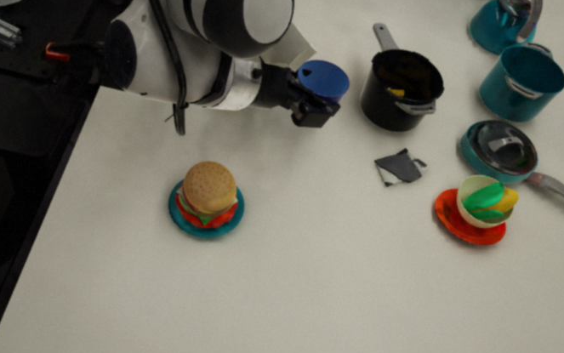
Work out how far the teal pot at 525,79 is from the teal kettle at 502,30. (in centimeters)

Approximately 10.5 cm.

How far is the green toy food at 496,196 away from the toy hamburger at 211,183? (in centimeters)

Approximately 39.3 cm.

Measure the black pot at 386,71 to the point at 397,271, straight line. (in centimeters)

Approximately 35.1 cm.

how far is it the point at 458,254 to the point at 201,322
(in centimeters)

Approximately 37.0 cm.

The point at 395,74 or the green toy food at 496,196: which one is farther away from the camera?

The point at 395,74.

